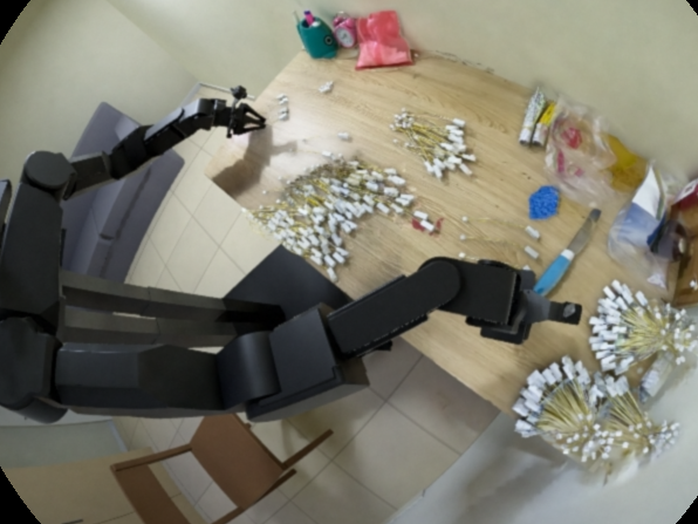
What's the distance from my viewpoint to the wire bundles @ 637,339 (m)? Tell me briefly.
Seen from the camera, the wire bundles @ 637,339 lies at a depth of 0.287 meters.
What's the distance from my viewpoint to the blue-handled utensil @ 555,273 (m)? Tell me briefly.
Seen from the camera, the blue-handled utensil @ 555,273 lies at a depth of 0.396 meters.
What's the distance from my viewpoint to the point at 337,83 (m)? Tell me briefly.
Seen from the camera, the point at 337,83 lies at a depth of 0.657 meters.
What's the distance from my viewpoint to the point at 100,412 (m)? Tell me briefly.
Seen from the camera, the point at 100,412 lies at a depth of 0.227 meters.
What's the distance from my viewpoint to the point at 286,408 (m)? Tell me briefly.
Seen from the camera, the point at 286,408 lies at a depth of 0.302 meters.
What's the distance from my viewpoint to the point at 228,469 (m)? Tell me briefly.
Seen from the camera, the point at 228,469 lies at a depth of 0.895 meters.
How far away does the point at 572,420 sit from the point where this was shot (m)? Tell me briefly.
Along the camera's viewing axis, the point at 572,420 is 0.299 meters out.
Looking at this photo, is the point at 447,439 farther from the camera than the point at 579,410?
yep
